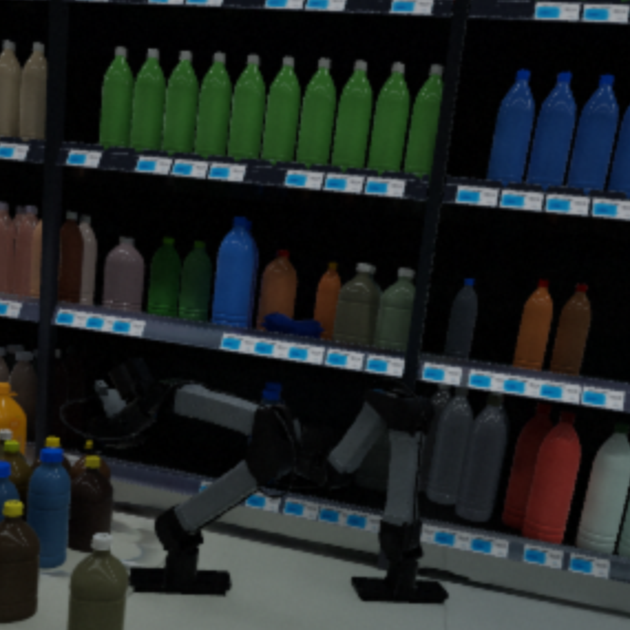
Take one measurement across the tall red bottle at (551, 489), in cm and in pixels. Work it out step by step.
Actual size ≈ 27.1 cm
Edges: (541, 541), (566, 422)
Apparent size = √((566 - 541)² + (541 - 422)²) = 122 px
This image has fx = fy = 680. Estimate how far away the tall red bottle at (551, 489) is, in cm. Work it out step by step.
Depth = focal length × actual size / apparent size = 680 × 27.1 / 122 = 151.0 cm
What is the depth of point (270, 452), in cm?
117.3
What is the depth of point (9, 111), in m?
1.63
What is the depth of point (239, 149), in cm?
150.6
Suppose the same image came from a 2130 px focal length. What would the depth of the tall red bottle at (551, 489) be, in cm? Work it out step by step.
Depth = focal length × actual size / apparent size = 2130 × 27.1 / 122 = 473.1 cm
